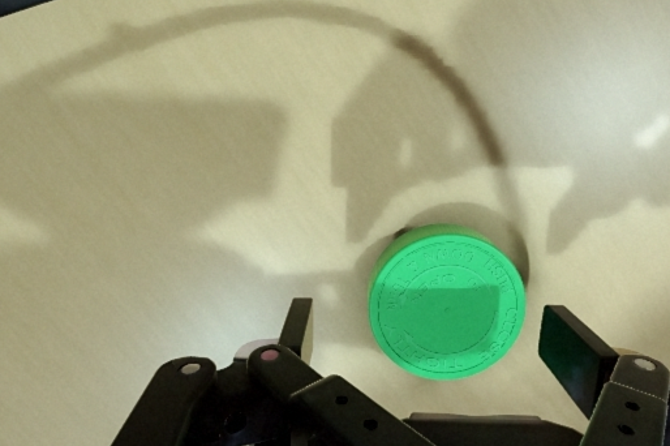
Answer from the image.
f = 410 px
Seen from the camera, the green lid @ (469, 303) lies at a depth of 179 millimeters.
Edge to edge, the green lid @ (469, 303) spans 69 millimeters.
